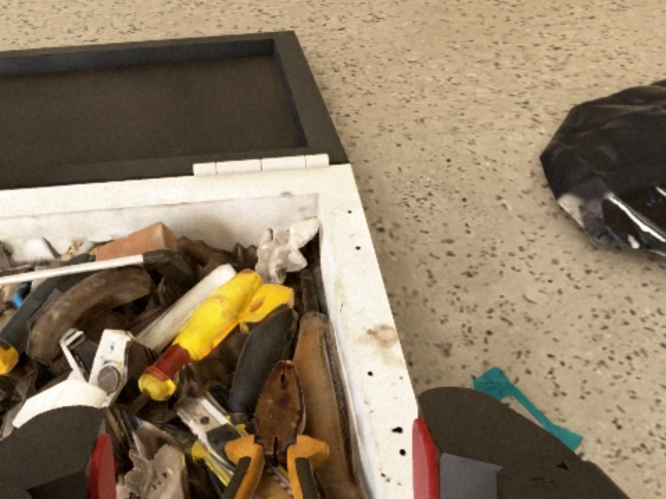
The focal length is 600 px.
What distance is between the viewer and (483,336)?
43.6 cm

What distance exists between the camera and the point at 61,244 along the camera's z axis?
0.390 meters

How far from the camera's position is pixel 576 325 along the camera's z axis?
448 millimetres

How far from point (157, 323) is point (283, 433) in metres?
0.120

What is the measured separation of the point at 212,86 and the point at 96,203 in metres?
0.245

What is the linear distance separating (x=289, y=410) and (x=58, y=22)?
0.638 meters

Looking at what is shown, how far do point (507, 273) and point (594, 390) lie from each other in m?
0.103

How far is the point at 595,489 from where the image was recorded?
0.149m

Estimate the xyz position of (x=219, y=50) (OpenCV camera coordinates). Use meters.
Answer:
(-0.124, -0.216, 0.638)

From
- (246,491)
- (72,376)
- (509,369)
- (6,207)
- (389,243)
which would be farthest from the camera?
(389,243)

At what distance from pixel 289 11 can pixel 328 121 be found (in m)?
0.353

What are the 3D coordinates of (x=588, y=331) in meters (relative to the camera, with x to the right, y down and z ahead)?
(0.175, 0.057, 0.445)

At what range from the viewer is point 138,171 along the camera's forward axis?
1.311 ft

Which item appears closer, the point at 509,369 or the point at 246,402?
the point at 246,402

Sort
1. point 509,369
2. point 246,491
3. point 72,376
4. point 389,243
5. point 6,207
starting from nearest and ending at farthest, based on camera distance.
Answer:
1. point 246,491
2. point 72,376
3. point 6,207
4. point 509,369
5. point 389,243

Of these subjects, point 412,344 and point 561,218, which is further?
point 561,218

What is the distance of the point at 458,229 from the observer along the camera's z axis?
506mm

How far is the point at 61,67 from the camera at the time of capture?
0.615 meters

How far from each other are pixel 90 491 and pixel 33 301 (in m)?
0.215

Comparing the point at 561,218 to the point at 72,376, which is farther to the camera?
the point at 561,218

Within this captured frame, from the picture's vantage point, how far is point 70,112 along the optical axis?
52.6 cm

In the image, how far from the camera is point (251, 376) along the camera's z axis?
34.6 centimetres

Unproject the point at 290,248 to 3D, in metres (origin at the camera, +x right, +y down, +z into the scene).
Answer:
(-0.028, 0.000, 0.382)
